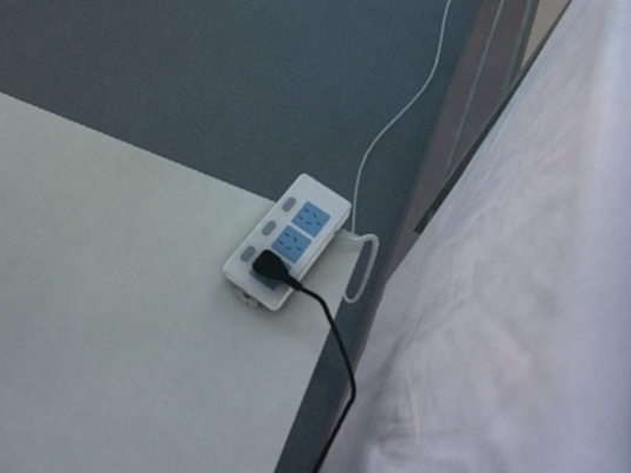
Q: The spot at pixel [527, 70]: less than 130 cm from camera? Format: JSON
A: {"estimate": true}
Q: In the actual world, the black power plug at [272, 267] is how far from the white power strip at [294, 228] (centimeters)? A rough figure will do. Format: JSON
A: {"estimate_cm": 7}
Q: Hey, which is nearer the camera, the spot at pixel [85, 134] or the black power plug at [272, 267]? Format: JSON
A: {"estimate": "black power plug at [272, 267]"}
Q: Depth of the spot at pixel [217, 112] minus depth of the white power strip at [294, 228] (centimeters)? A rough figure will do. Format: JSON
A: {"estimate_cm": 100}
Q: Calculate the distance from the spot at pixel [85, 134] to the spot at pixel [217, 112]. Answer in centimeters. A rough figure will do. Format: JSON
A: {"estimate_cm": 98}
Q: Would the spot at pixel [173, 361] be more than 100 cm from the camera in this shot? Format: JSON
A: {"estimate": false}
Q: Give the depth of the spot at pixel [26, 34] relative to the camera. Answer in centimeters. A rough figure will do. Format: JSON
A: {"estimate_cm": 160}
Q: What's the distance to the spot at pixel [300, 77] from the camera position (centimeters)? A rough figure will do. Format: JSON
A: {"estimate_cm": 161}
